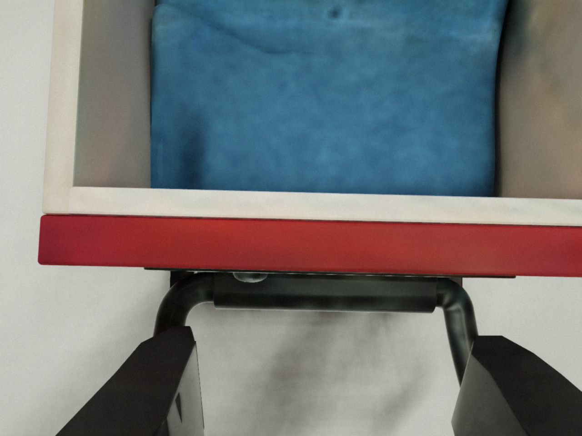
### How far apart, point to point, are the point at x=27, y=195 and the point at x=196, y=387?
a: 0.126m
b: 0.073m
a

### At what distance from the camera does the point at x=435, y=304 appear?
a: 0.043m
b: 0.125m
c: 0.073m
b

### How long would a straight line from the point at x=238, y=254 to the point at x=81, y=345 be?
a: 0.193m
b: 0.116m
b

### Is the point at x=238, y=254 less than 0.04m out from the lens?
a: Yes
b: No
b

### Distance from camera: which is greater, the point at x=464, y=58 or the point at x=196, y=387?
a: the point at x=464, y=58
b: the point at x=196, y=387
a

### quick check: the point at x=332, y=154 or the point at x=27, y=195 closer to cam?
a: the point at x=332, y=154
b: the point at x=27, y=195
a

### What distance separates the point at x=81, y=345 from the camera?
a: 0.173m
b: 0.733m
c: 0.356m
a

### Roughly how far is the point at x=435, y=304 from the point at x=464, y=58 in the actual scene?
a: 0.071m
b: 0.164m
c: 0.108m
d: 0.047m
a

